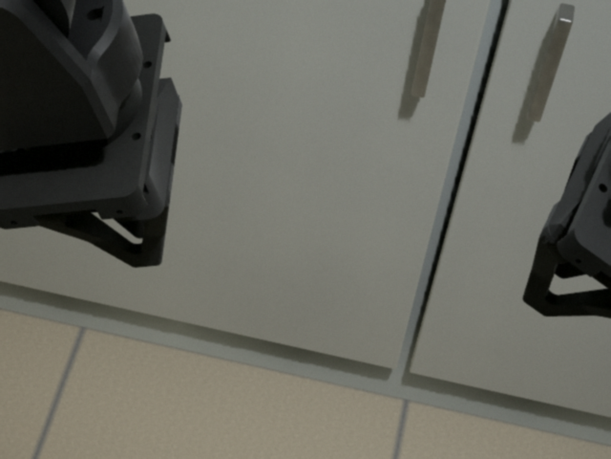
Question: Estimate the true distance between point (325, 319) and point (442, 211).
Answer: 0.23 m

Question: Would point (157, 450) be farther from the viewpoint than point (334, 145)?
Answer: yep

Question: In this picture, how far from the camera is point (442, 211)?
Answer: 1.34 m

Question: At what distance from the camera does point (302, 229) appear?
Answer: 1.38 m

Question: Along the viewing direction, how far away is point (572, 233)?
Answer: 0.54 m

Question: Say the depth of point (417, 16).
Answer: 1.12 m

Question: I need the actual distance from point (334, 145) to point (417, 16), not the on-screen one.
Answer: 0.19 m

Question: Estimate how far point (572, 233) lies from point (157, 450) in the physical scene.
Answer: 1.09 m

